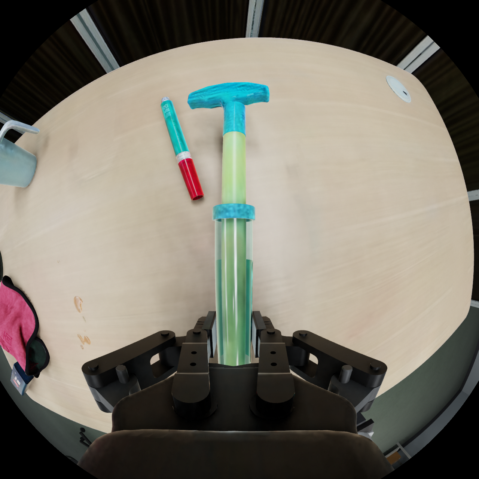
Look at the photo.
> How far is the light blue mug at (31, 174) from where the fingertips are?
40.4cm.
